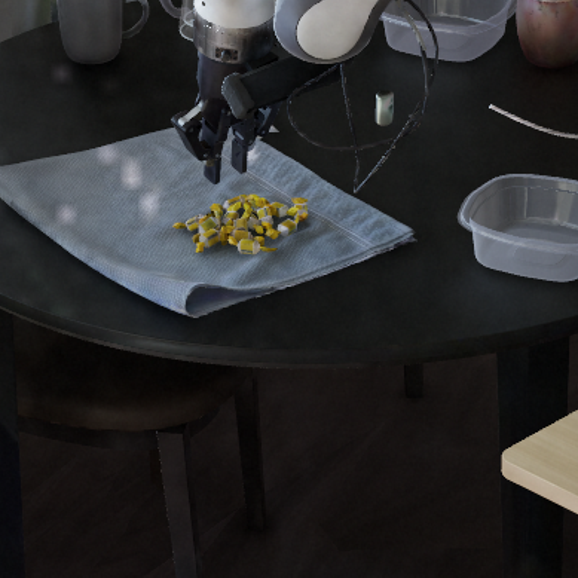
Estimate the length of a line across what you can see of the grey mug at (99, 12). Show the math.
Actual size ~ 11.6 cm
Opposite edges: (58, 17), (148, 7)
Size in pixels = sqrt((148 - 58)**2 + (17 - 7)**2) = 91 px
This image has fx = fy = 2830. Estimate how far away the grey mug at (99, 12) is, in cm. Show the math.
Depth = focal length * actual size / size in pixels = 2830 * 11.6 / 91 = 360.7 cm
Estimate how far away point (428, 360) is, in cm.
296.6
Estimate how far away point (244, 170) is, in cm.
313.5
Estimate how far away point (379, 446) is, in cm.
420.5
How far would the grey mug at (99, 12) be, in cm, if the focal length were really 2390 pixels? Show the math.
Depth = focal length * actual size / size in pixels = 2390 * 11.6 / 91 = 304.7 cm
